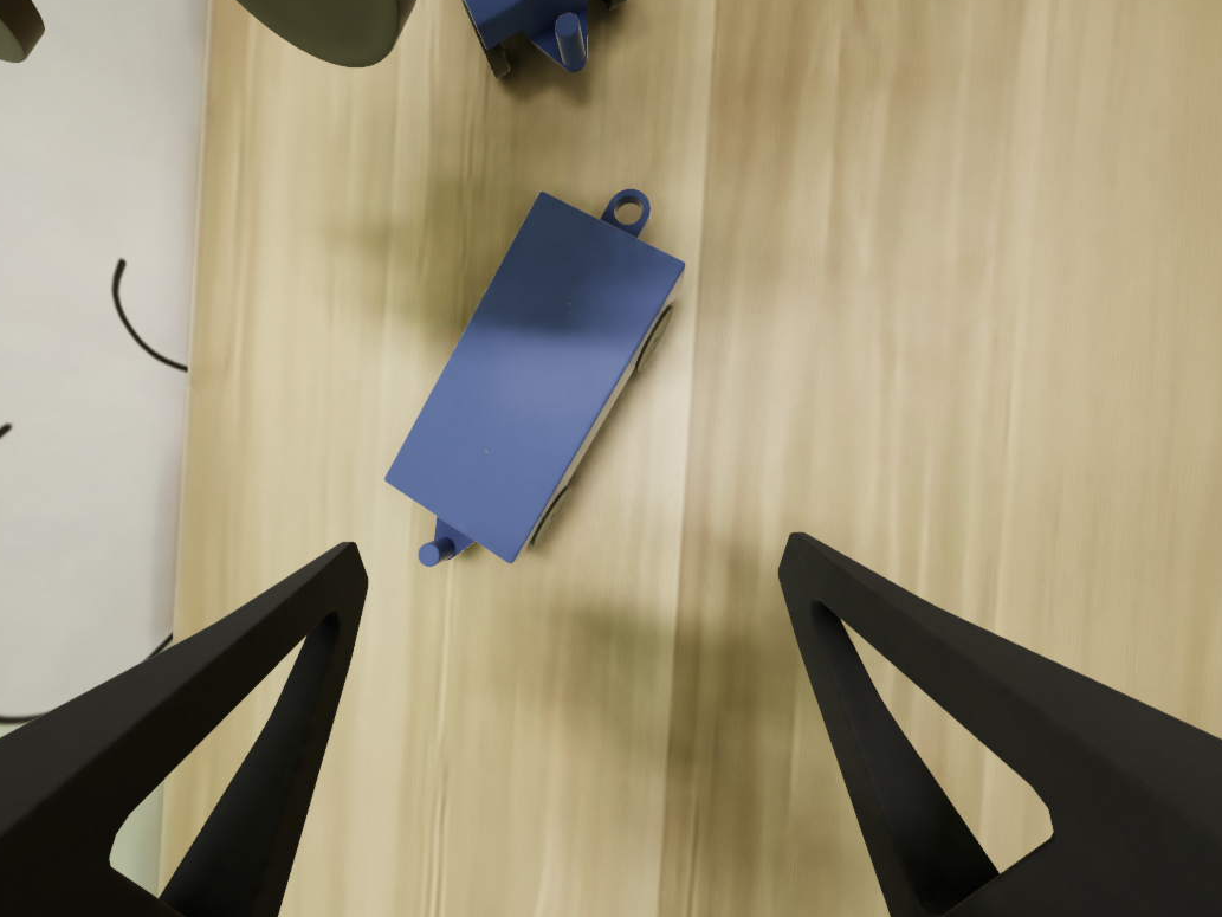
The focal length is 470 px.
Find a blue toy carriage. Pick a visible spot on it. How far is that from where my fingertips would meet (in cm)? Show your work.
Where the fingertips would meet: at (574, 559), depth ≈ 11.1 cm
Blue toy carriage: at (575, 289), depth ≈ 20.2 cm
Ahead = object depth − fingertip depth = 20.2 − 11.1 = 9.1 cm
Right of the fingertips ≈ 0.1 cm
Down from the fingertips ≈ -9.3 cm
Distance = √(ahead² + right² + down²) = √(9.1² + 0.1² + (-9.3)²) = 13.0 cm
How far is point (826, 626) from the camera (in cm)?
9.8
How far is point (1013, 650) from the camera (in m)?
0.064
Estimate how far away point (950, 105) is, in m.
0.217
